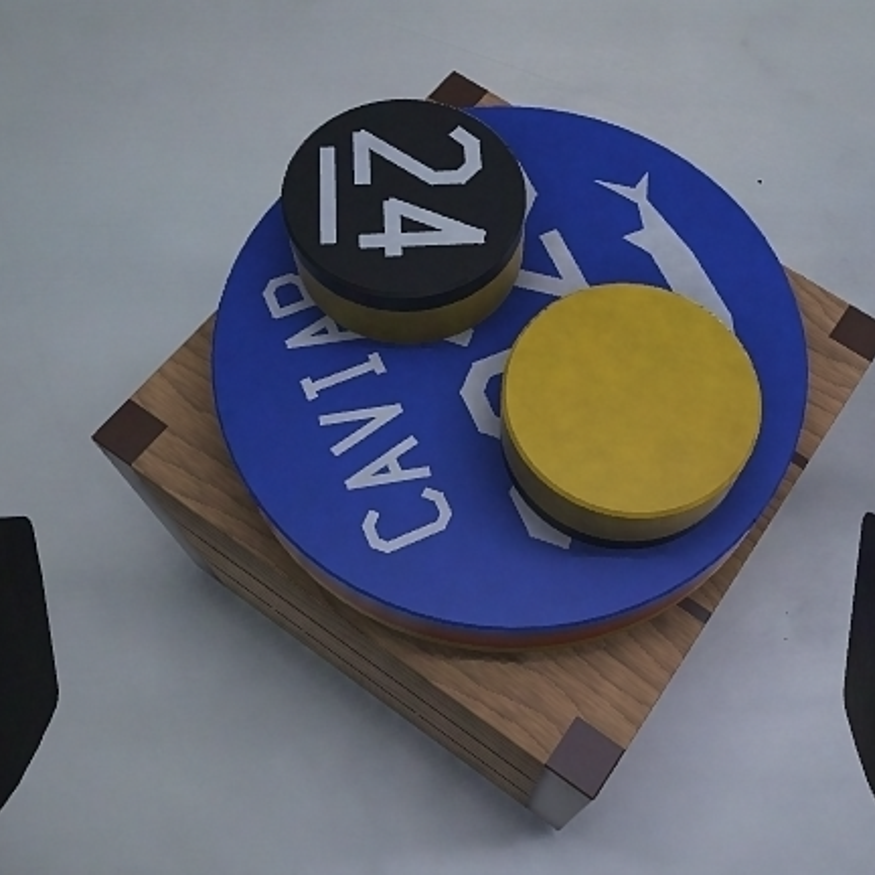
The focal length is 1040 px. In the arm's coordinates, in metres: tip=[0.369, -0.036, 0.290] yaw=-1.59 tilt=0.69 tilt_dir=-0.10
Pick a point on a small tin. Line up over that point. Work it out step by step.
Small tin: at (632, 460)
Going straight down, the gripper lands at: (468, 802)
Offset right in the image ≈ 0.030 m
Offset up in the image ≈ 0.049 m
Image right, in the arm's axes = (cos(yaw), sin(yaw)) = (cos(-1.59), sin(-1.59)) = (-0.019, -1.000)
Image up, in the arm's axes = (-sin(yaw), cos(yaw)) = (1.000, -0.019)
Move = offset right × image right + offset up × image up = 0.030 × (-0.019, -1.000) + 0.049 × (1.000, -0.019) = (0.048, -0.031) m
Goal = tip + move = (0.369, -0.036) + (0.048, -0.031) = (0.417, -0.067) m
Length of the move = √(0.048² + (-0.031)²) = 0.057 m
Already lined up (within 0.02 m)? 0.057 ≥ 0.02, so no
